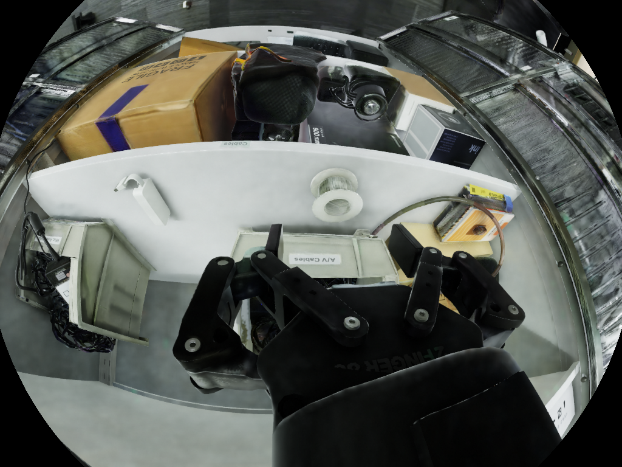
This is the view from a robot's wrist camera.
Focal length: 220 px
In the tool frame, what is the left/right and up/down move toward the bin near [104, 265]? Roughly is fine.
left 35 centimetres, down 9 centimetres

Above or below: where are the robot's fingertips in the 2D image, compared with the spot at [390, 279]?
above

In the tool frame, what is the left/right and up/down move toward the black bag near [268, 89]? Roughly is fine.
left 7 centimetres, up 14 centimetres

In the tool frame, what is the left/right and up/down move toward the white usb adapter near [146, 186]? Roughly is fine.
left 20 centimetres, up 3 centimetres

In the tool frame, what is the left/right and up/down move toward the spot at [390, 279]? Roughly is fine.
right 8 centimetres, down 10 centimetres

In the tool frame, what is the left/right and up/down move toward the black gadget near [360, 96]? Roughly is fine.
right 10 centimetres, up 14 centimetres

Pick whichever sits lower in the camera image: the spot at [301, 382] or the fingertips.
the spot at [301, 382]

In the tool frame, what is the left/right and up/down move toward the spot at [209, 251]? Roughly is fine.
left 19 centimetres, down 12 centimetres

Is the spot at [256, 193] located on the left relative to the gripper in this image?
yes

